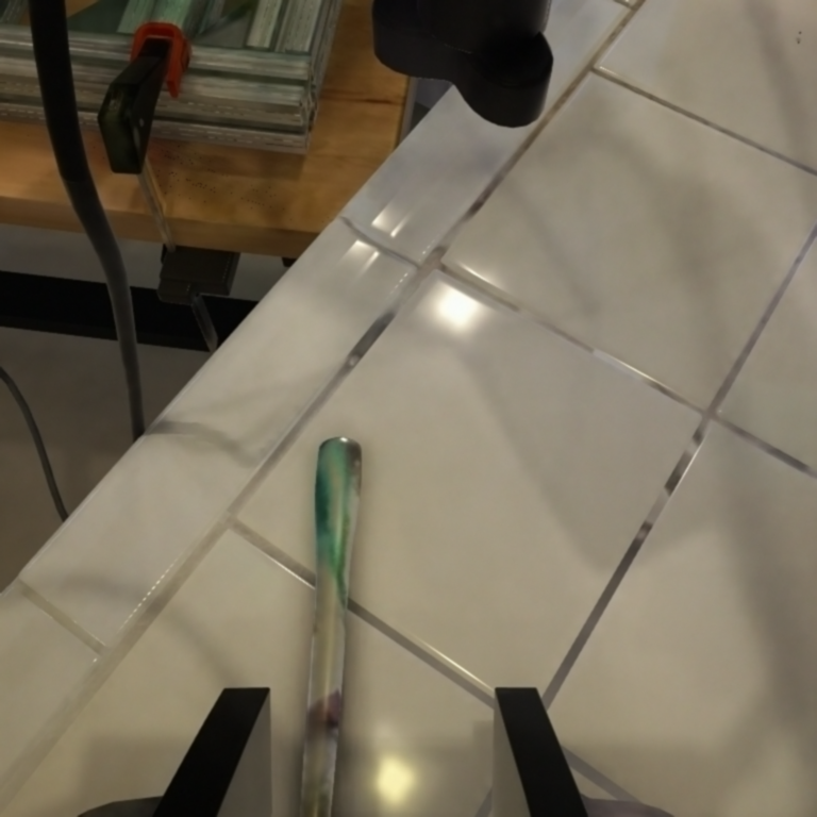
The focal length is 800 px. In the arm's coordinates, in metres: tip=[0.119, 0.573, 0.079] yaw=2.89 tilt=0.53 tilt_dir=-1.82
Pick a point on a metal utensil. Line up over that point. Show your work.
Metal utensil: at (334, 459)
Where the gripper would land: (395, 756)
Offset right in the image ~ -0.019 m
Offset up in the image ~ 0.083 m
Image right, in the arm's axes = (cos(yaw), sin(yaw)) = (cos(2.89), sin(2.89)) = (-0.969, 0.249)
Image up, in the arm's axes = (-sin(yaw), cos(yaw)) = (-0.249, -0.969)
Move = offset right * image right + offset up * image up = -0.019 * (-0.969, 0.249) + 0.083 * (-0.249, -0.969) = (-0.002, -0.085) m
New position = tip + move = (0.119, 0.573) + (-0.002, -0.085) = (0.117, 0.488) m
Distance to move = sqrt((-0.002)**2 + (-0.085)**2) = 0.085 m
Lined up before moving (within 0.02 m)? 0.085 >= 0.02, so no
